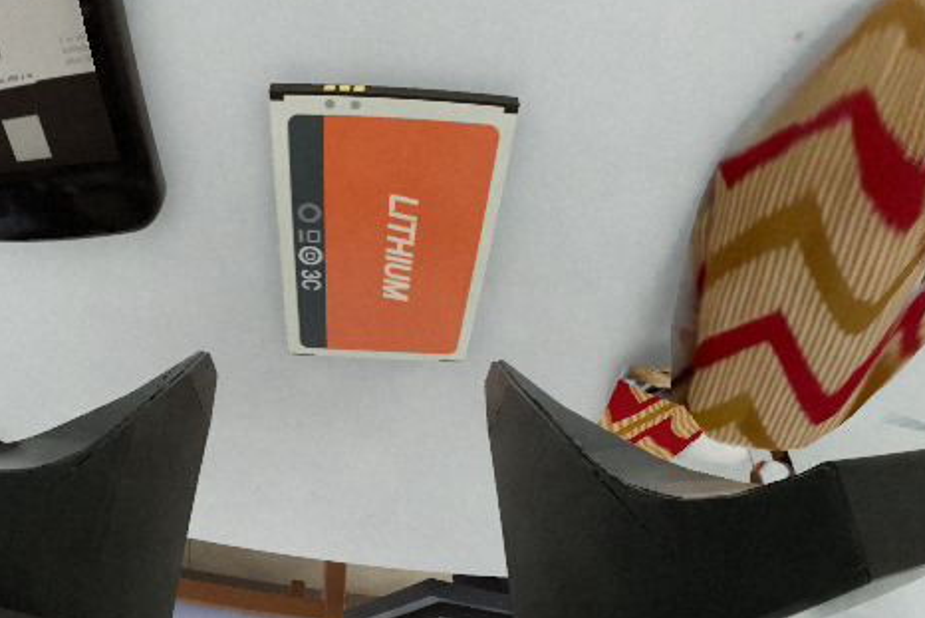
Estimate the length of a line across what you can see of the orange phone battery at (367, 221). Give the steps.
Actual size ~ 5.4 cm
Edges: (278, 217), (494, 227)
Apparent size = sqrt((494 - 278)**2 + (227 - 217)**2) = 216 px
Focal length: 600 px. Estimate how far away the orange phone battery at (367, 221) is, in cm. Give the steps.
Depth = focal length * actual size / apparent size = 600 * 5.4 / 216 = 15.0 cm
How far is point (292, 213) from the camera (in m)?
0.146
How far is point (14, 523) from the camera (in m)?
0.062
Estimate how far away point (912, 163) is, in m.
0.089
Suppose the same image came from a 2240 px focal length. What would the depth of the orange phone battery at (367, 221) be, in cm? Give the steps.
Depth = focal length * actual size / apparent size = 2240 * 5.4 / 216 = 56.0 cm
